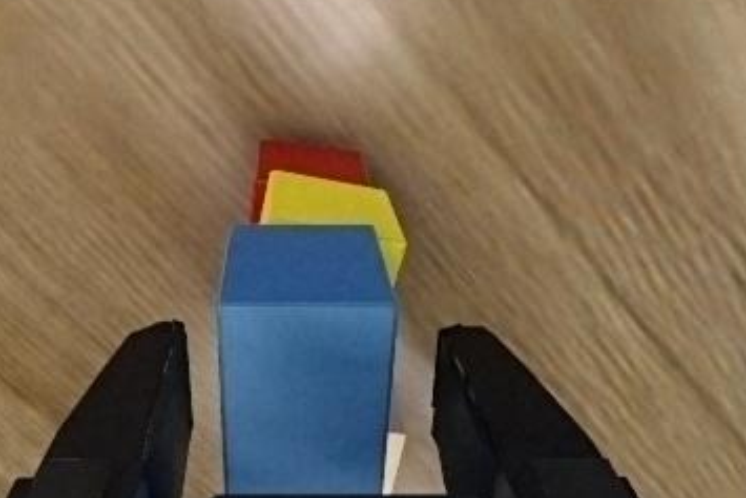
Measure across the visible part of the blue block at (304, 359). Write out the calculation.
True size: about 3.0 cm
Endpoints: (218, 359), (394, 359)
Apparent size = 394 - 218 = 176 px
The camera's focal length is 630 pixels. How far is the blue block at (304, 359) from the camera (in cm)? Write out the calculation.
Distance = focal length * true size / apparent size = 630 * 3.0 / 176 = 10.7 cm
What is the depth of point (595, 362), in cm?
21.8
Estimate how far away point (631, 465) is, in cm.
23.6
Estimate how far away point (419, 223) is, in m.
0.197
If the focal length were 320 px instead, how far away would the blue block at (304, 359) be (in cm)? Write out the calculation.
Distance = focal length * true size / apparent size = 320 * 3.0 / 176 = 5.5 cm
